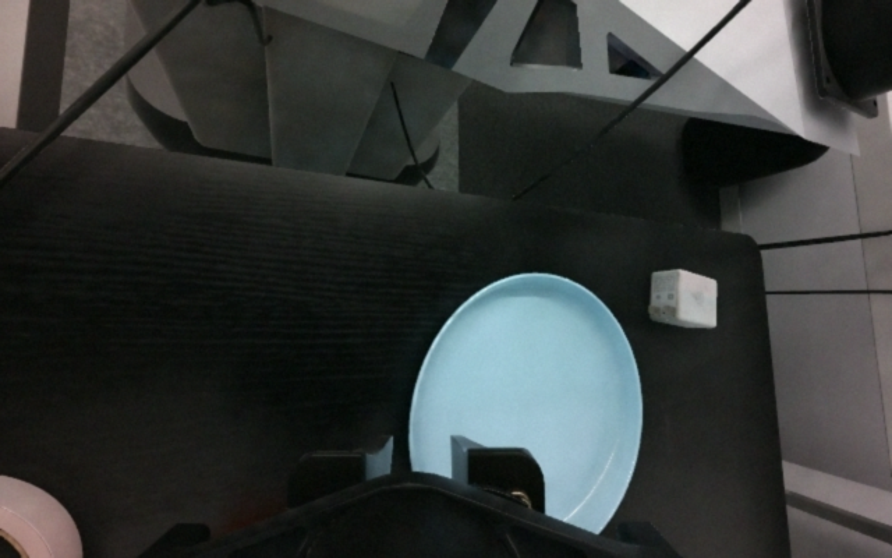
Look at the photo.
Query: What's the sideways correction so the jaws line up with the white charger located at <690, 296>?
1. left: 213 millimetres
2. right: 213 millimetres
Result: 2. right: 213 millimetres
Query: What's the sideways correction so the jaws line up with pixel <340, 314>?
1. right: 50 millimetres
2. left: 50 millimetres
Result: 2. left: 50 millimetres
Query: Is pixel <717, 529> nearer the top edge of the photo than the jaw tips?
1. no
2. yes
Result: 1. no
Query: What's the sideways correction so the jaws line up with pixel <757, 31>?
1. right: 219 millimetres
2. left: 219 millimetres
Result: 1. right: 219 millimetres
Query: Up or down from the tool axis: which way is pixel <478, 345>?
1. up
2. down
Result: 1. up
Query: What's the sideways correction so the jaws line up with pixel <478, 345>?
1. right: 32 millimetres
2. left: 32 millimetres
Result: 1. right: 32 millimetres
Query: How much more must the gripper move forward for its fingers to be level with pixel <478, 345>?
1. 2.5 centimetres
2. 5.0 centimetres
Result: 2. 5.0 centimetres
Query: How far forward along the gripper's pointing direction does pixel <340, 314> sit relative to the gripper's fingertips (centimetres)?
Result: 1.7 centimetres
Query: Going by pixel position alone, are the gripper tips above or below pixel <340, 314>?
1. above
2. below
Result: 2. below
